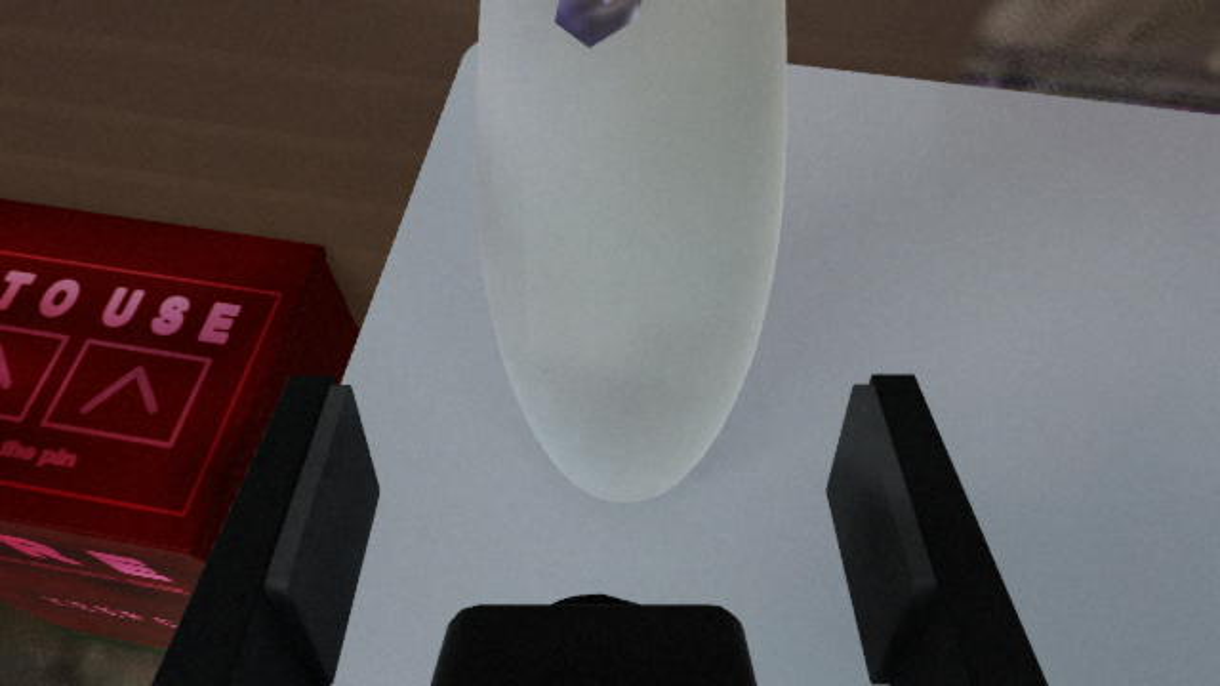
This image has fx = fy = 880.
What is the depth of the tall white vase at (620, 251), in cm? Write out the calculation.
True size ≈ 6.6 cm
Edges: (480, 251), (777, 251)
Size in the image = 777 − 480 = 297 px
Distance = focal length × true size / size in the image = 880 × 6.6 / 297 = 19.6 cm
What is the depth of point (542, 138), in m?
0.153
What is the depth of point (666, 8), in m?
0.131
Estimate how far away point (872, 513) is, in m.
0.127
